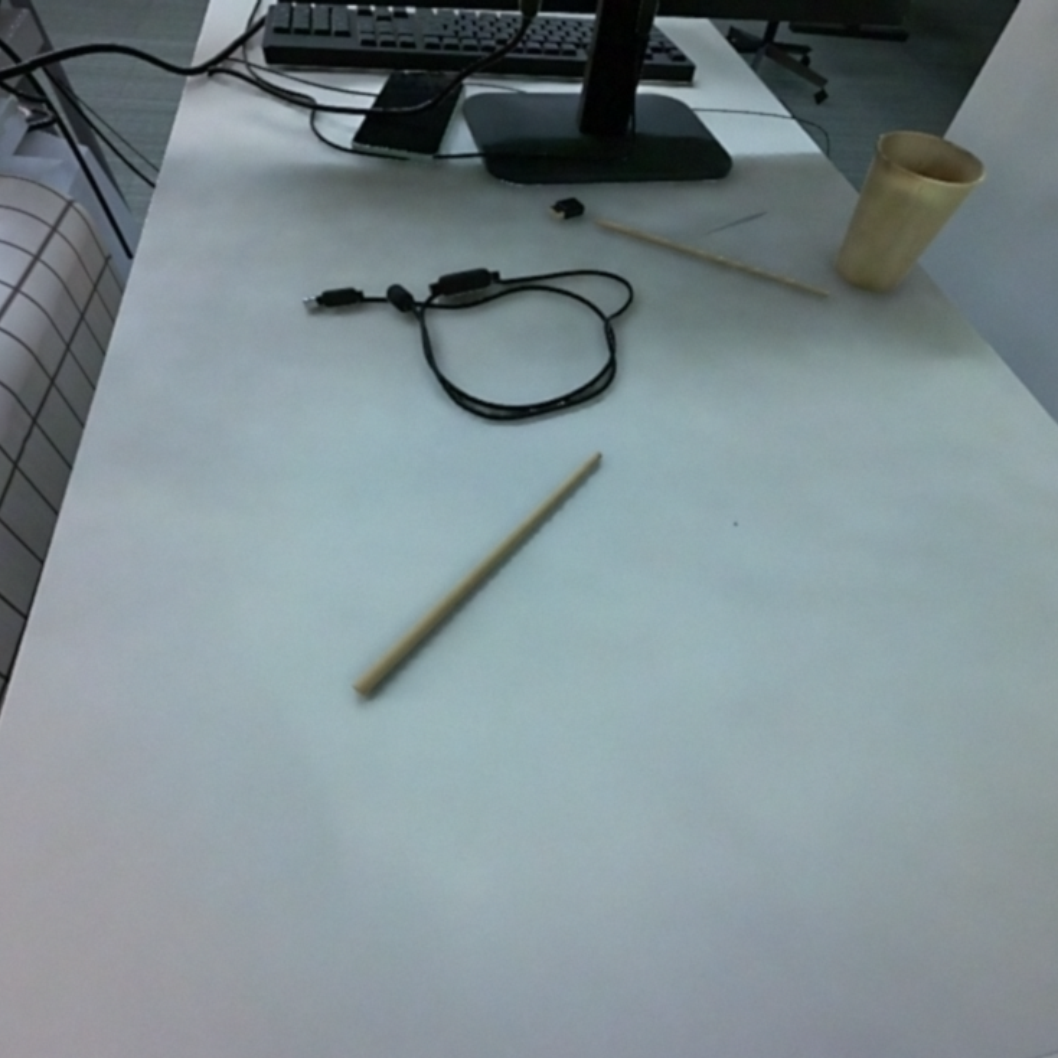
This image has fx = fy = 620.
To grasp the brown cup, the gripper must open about 64 millimeters.
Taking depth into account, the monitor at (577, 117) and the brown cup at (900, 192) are 293 millimeters apart.
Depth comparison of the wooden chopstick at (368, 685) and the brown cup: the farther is the brown cup.
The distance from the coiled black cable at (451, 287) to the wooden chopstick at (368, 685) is 279 millimeters.
